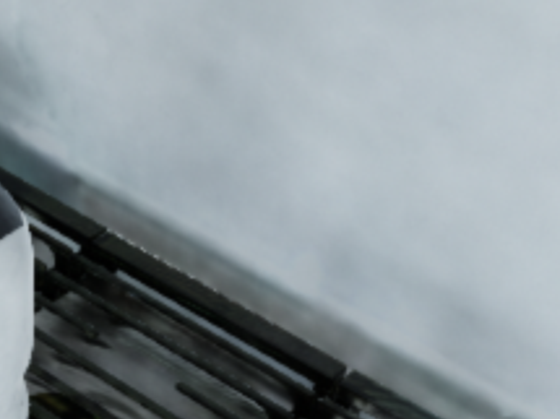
Depth comparison between the point at (212, 394) and the point at (1, 196): which is farther? The point at (212, 394).
In this image, is the hob grate at pixel (246, 321) over 600 millimetres away from the camera? Yes.
Could you work out the distance between the hob grate at pixel (246, 321) and the point at (339, 342)? 95 millimetres.
What's the z-distance of the point at (522, 22) from the camera? 915 millimetres.
What is the depth value of the point at (339, 342)? 1127 millimetres.
